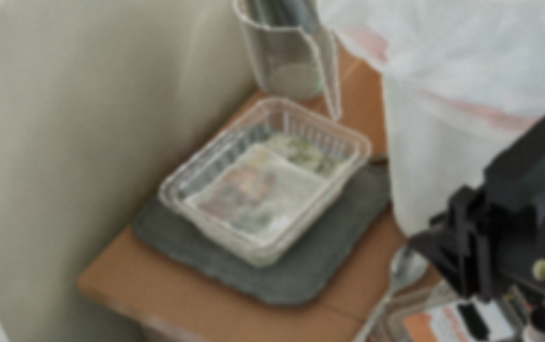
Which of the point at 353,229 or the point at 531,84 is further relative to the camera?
the point at 353,229

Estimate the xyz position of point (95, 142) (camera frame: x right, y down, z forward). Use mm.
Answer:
(-174, -29, 783)

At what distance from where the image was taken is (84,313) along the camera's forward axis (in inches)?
34.12

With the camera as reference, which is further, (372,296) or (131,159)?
(131,159)

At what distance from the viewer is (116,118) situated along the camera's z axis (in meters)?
0.801

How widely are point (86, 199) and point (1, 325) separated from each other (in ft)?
0.469

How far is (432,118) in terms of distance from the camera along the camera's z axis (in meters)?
0.628

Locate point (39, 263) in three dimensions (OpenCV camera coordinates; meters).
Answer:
(-0.224, 0.090, 0.771)

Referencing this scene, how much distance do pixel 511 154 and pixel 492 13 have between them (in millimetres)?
106

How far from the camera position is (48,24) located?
675 millimetres

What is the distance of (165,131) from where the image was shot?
2.913 feet

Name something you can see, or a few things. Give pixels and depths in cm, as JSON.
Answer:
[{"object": "gray mat", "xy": [355, 208], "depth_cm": 80.6}, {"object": "metal spoon", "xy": [402, 270], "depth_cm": 75.3}, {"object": "clear plastic measuring jug", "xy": [296, 75], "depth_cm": 91.1}, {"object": "clear plastic package", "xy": [355, 152], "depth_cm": 77.6}]

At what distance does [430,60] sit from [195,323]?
33.5 cm

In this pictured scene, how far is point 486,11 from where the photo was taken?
528mm

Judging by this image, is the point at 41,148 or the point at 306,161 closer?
the point at 41,148

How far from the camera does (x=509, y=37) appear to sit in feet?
1.748

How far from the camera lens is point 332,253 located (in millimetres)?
768

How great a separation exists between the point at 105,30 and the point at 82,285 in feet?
0.816
